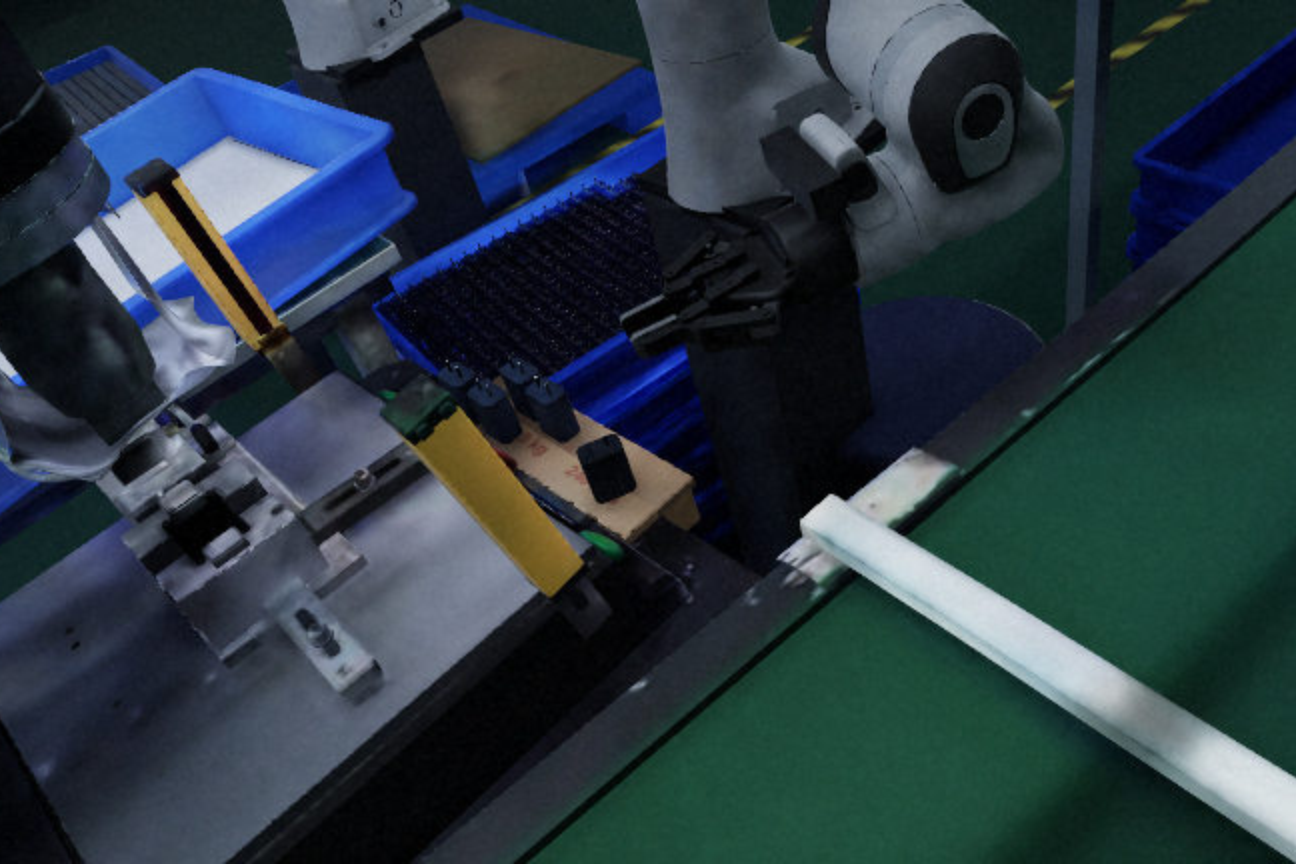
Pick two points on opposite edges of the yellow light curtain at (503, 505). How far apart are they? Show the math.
Real span ≈ 3.4 cm
Edge pixels: (480, 527), (523, 488)
Span in the image = √((523 − 480)² + (527 − 488)²) = 58 px
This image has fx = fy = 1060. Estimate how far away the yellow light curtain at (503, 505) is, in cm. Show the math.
Distance from the camera = focal length × real span / span in the image = 1060 × 3.4 / 58 = 62.1 cm
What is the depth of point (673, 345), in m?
0.779
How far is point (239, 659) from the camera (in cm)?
71.9
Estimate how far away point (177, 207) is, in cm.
80.3
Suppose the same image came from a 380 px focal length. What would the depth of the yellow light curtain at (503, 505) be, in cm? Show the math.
Distance from the camera = focal length × real span / span in the image = 380 × 3.4 / 58 = 22.3 cm
